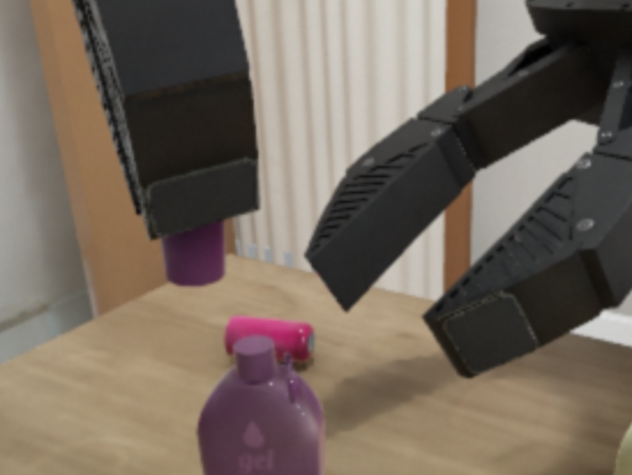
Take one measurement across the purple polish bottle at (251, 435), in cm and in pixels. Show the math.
Physical size ≈ 3.8 cm
Endpoints: (196, 435), (324, 435)
Size in pixels = 324 - 196 = 128 px
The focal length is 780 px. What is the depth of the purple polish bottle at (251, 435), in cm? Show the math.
Depth = focal length · physical size / size in pixels = 780 · 3.8 / 128 = 23.2 cm
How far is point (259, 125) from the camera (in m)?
2.081
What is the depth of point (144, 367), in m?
0.338
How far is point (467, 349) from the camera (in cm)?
22.1
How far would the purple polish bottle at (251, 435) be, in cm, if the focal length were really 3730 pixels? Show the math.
Depth = focal length · physical size / size in pixels = 3730 · 3.8 / 128 = 110.7 cm
